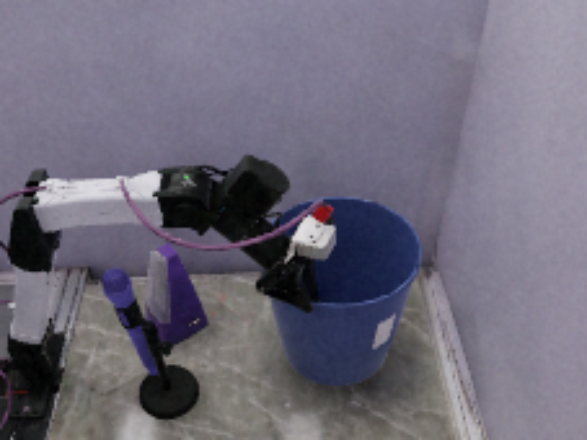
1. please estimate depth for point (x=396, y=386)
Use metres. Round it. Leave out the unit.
1.13
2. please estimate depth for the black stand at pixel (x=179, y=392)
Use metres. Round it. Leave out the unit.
1.09
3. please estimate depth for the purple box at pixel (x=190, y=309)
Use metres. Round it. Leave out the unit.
1.18
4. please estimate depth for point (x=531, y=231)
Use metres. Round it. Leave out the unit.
0.87
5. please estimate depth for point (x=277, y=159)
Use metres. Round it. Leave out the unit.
1.20
